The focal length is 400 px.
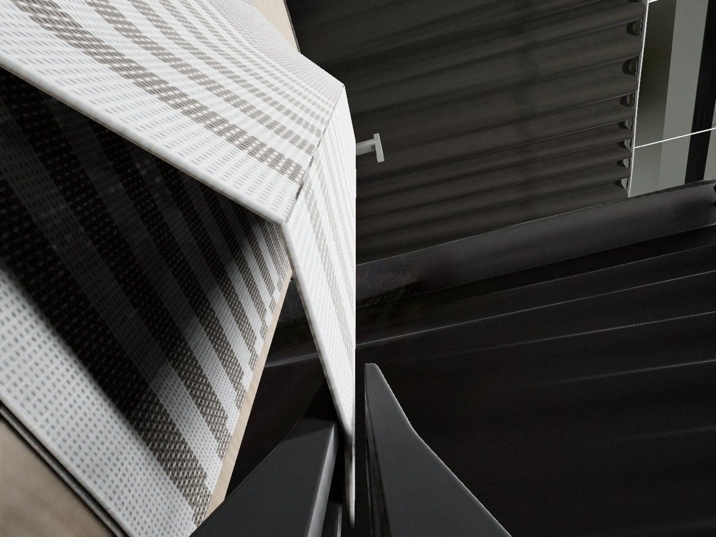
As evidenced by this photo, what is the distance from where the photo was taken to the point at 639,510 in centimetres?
103.0

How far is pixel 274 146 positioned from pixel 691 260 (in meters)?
1.934

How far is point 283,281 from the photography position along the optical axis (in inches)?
10.02

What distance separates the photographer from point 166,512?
106 mm

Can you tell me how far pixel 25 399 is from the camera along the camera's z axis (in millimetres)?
76

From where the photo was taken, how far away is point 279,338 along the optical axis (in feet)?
6.044

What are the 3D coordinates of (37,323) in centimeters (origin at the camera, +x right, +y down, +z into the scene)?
(-6.5, 1.1, 8.2)

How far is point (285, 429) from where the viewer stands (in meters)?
1.384

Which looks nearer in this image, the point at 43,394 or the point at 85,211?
the point at 43,394

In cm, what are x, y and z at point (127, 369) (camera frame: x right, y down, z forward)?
(-5.9, 2.6, 10.3)

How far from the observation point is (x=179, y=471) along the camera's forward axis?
11.4 cm

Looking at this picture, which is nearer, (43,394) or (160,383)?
(43,394)

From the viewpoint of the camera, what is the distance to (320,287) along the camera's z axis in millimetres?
72

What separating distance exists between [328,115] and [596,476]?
1.316 m

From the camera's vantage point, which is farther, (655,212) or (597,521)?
(655,212)

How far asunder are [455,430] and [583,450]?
36.0cm

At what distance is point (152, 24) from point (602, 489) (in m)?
1.381
